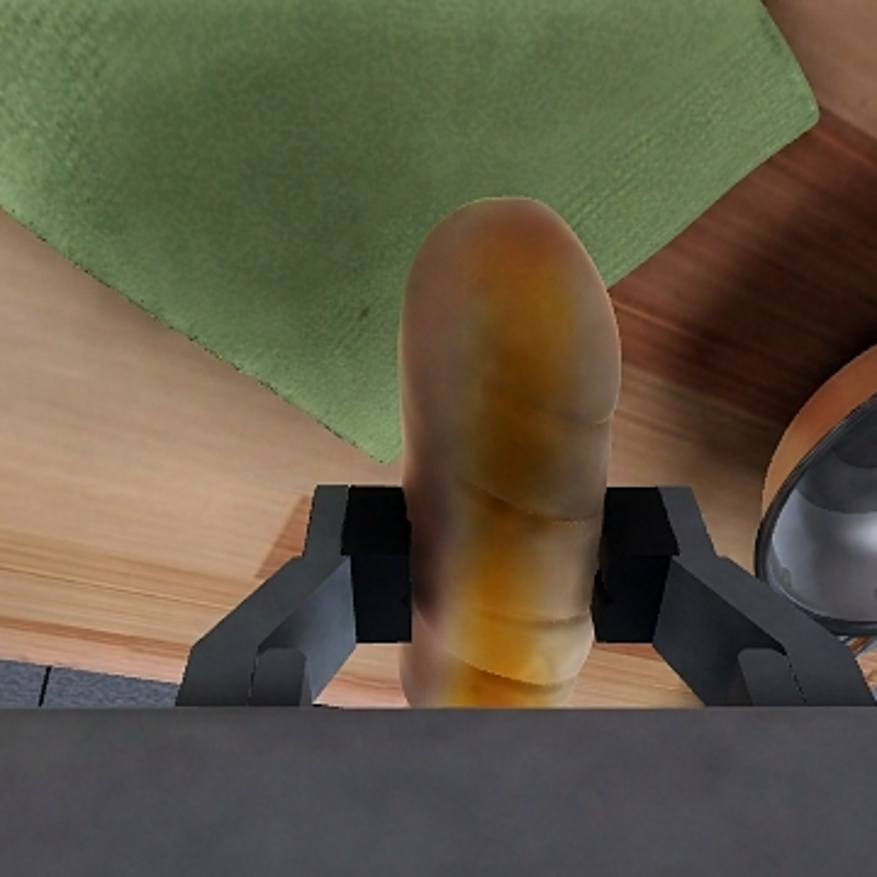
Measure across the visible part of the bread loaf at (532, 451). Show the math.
True size ≈ 2.7 cm
Endpoints: (401, 451), (610, 451)
Size in the image = 610 - 401 = 209 px
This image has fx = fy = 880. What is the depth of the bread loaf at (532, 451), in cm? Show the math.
Distance from the camera = focal length · true size / size in the image = 880 · 2.7 / 209 = 11.4 cm
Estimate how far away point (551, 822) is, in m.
0.078
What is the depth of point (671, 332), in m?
0.185
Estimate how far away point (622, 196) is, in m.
0.153
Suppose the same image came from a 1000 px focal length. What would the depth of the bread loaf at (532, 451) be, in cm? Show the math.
Distance from the camera = focal length · true size / size in the image = 1000 · 2.7 / 209 = 12.9 cm
